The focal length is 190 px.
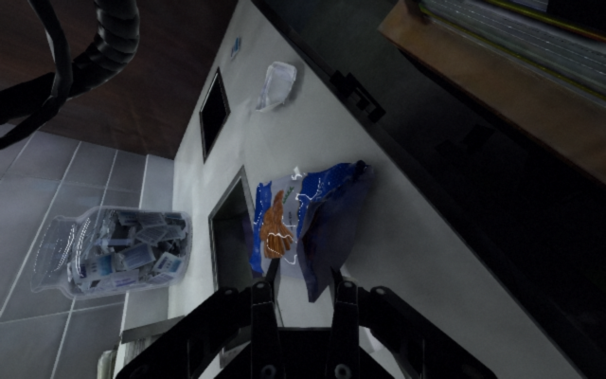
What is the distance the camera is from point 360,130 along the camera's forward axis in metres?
0.189

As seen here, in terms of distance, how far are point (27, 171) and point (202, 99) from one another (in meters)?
0.562

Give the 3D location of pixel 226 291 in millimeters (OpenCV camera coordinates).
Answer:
(-46, 62, 115)

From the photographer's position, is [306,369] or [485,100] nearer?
[306,369]

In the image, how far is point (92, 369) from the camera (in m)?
0.440

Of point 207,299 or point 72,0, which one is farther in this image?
point 72,0

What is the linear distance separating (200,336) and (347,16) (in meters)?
1.998

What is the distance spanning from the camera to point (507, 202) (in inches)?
24.05

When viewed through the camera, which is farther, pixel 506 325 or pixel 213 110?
pixel 213 110

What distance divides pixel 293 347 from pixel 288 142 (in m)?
0.236

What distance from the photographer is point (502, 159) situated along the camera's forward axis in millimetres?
723

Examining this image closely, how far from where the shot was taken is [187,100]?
75.0 cm

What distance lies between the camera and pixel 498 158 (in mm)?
731

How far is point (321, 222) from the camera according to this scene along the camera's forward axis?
19.6cm

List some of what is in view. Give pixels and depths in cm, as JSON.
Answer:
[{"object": "metal napkin holder", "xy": [141, 333], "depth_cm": 39.7}, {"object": "napkins", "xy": [104, 363], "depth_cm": 42.7}]

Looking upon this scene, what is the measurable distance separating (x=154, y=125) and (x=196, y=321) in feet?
3.108

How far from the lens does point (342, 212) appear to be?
6.62 inches

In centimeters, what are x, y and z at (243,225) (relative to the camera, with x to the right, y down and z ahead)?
(-20.8, 12.5, 66.1)
